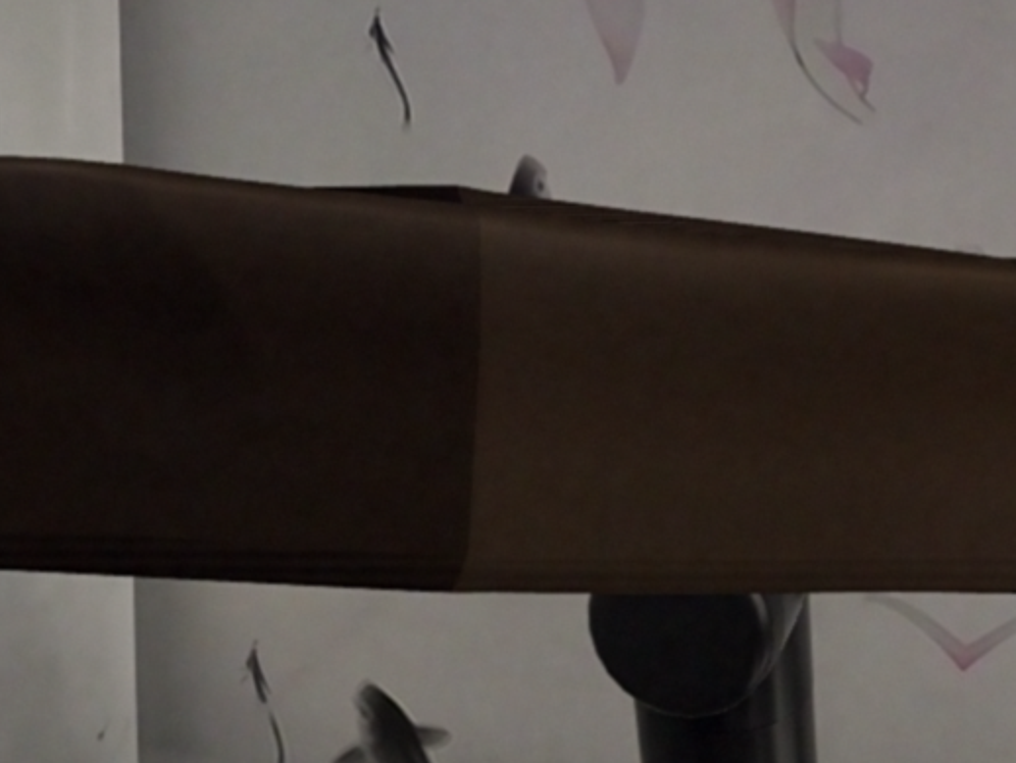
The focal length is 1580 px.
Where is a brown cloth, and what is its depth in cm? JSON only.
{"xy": [593, 414], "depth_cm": 15.8}
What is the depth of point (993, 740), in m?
0.843
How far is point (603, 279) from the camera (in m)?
0.158
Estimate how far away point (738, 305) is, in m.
0.164
